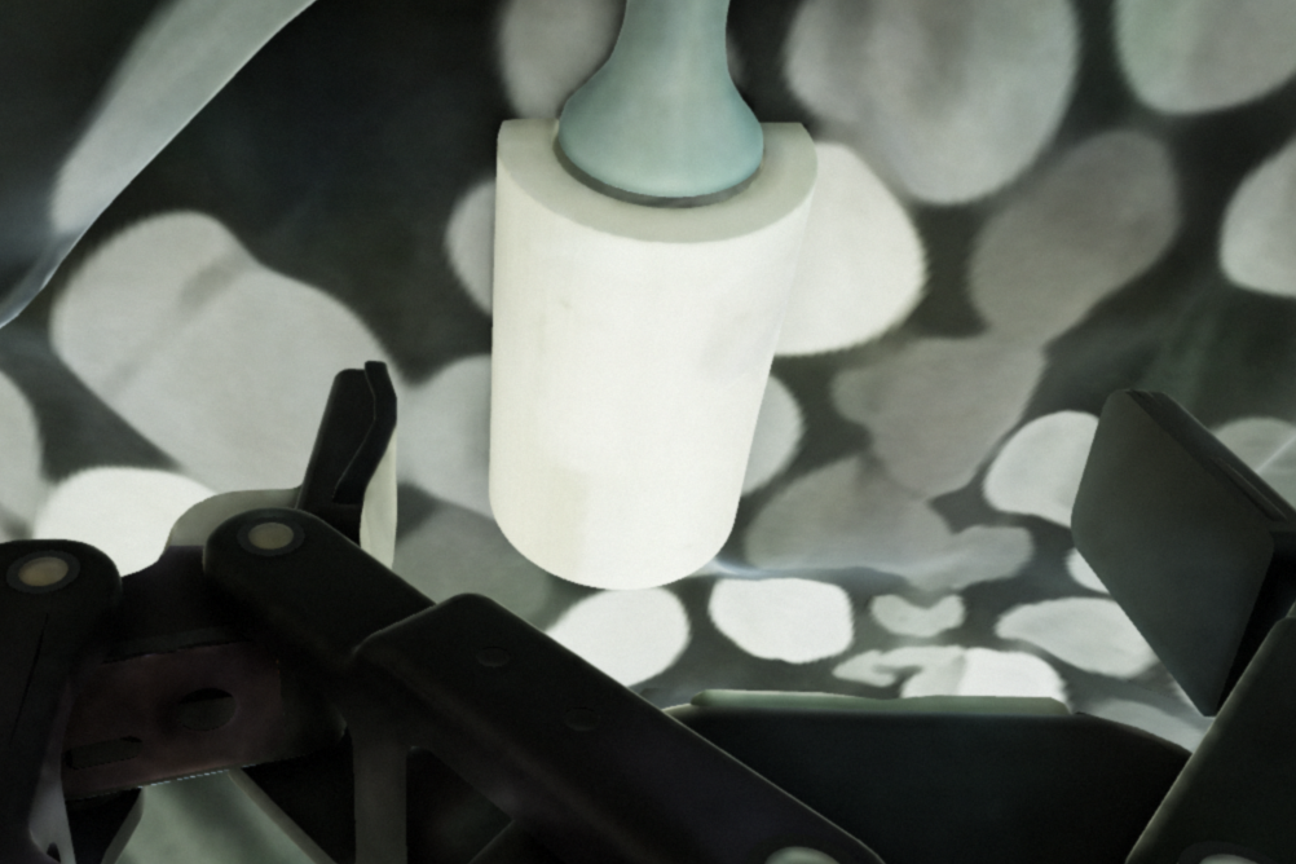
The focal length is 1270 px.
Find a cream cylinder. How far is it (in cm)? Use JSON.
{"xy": [598, 483], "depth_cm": 27.4}
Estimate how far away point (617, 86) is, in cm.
23.2
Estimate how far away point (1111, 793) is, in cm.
9.0
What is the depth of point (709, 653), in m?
0.402
